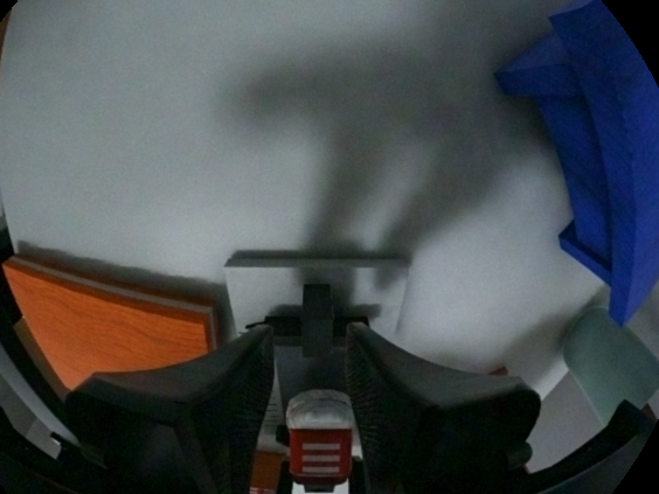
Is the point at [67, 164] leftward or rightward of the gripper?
left

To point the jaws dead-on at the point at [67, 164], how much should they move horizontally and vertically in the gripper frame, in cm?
left: 13.5 centimeters; up: 8.4 centimeters

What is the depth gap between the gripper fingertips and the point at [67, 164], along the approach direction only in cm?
around 1.3 centimeters

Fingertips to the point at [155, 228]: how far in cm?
around 9.1 centimeters

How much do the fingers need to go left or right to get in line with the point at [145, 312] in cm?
left: 8.3 centimeters

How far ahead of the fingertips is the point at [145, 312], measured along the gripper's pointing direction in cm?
around 1.7 centimeters

